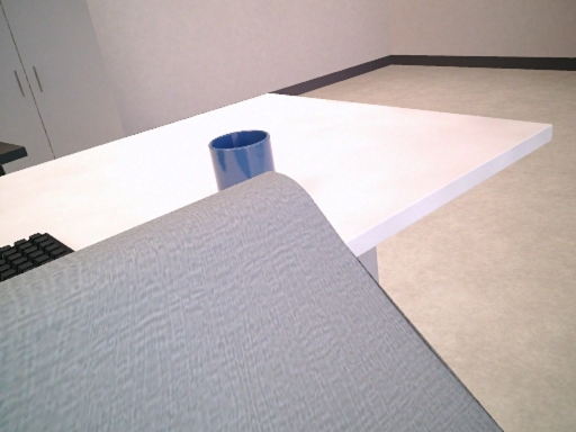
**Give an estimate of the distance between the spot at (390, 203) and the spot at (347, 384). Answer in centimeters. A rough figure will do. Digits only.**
37

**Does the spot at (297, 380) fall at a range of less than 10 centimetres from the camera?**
no

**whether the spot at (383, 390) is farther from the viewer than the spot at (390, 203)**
no

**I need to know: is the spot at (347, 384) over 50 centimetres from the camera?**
no

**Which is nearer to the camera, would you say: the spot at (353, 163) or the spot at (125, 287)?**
spot at (125, 287)

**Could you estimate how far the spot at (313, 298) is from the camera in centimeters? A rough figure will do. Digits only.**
34

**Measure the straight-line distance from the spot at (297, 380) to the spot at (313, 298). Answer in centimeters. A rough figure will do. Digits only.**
6

